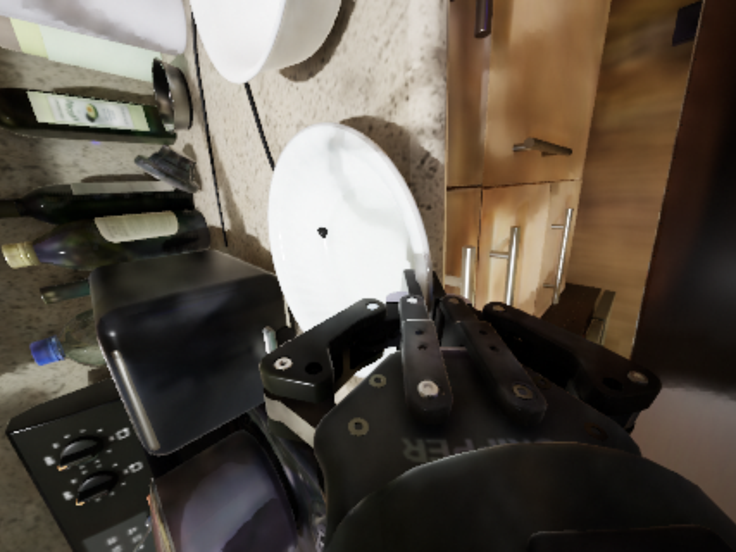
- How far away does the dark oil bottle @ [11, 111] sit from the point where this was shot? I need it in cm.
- Maybe 39.5 cm.
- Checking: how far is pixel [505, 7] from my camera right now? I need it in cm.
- Roughly 27.5 cm from the viewpoint.
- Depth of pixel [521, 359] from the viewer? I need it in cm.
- Its depth is about 12.1 cm.
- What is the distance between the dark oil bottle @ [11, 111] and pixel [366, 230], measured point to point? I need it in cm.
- Best guess: 55.5 cm.
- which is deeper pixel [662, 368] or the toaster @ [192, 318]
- The toaster @ [192, 318] is further away.
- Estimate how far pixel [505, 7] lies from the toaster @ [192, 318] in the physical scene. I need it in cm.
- Estimated: 44.5 cm.
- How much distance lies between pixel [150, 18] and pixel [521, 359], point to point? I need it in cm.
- Just about 54.1 cm.
